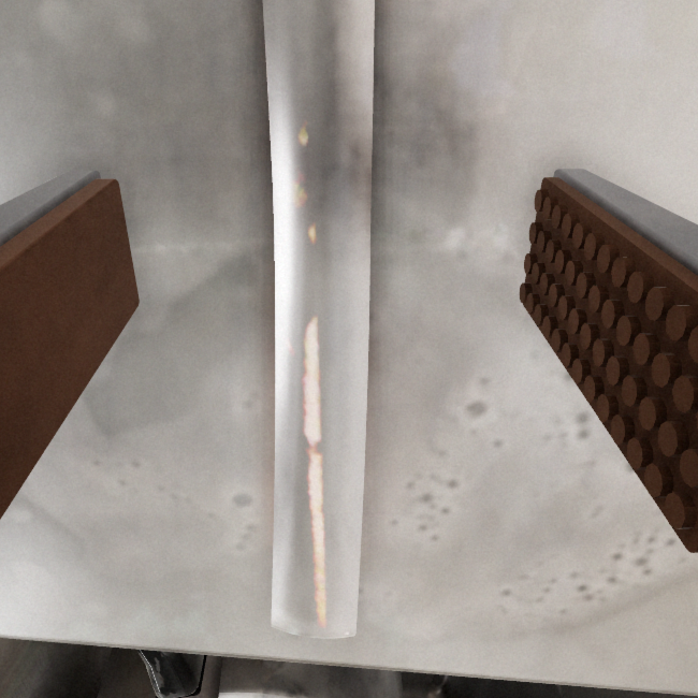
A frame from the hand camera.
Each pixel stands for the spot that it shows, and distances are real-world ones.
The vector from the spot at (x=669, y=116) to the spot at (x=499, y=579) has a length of 5 in.
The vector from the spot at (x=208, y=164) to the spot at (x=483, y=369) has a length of 3 in.
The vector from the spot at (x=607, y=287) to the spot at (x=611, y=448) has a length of 3 in.
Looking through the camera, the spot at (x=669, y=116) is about 4 in away.
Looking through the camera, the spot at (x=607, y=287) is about 3 in away.
